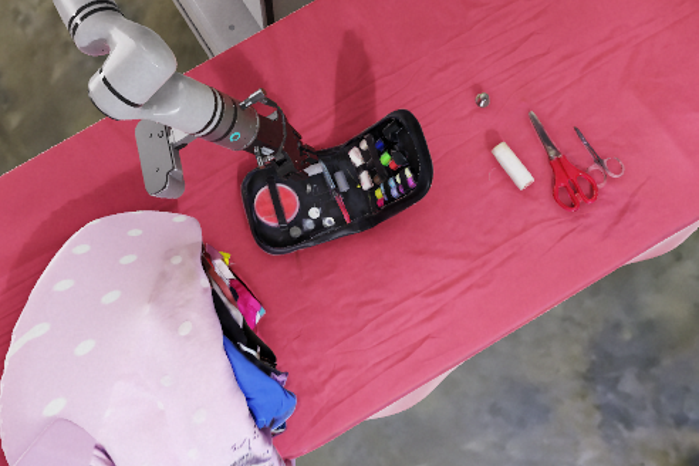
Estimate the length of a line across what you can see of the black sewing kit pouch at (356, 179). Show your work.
Physical size ≈ 25.7 cm
Edge pixels: (248, 224), (429, 150)
Apparent size = sqrt((429 - 248)^2 + (224 - 150)^2) = 196 px
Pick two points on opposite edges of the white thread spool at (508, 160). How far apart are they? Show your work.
Physical size ≈ 6.5 cm
Edge pixels: (497, 144), (527, 185)
Apparent size = sqrt((527 - 497)^2 + (185 - 144)^2) = 51 px
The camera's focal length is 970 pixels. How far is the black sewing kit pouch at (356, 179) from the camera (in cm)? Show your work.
Distance = focal length * physical size / apparent size = 970 * 25.7 / 196 = 127.2 cm
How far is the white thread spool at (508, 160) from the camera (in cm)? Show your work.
Distance = focal length * physical size / apparent size = 970 * 6.5 / 51 = 123.6 cm
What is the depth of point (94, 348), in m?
1.147
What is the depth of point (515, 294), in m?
1.216
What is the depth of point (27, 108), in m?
2.193
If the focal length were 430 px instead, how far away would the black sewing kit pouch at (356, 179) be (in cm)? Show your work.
Distance = focal length * physical size / apparent size = 430 * 25.7 / 196 = 56.4 cm
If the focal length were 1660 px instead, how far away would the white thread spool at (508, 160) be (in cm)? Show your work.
Distance = focal length * physical size / apparent size = 1660 * 6.5 / 51 = 211.6 cm
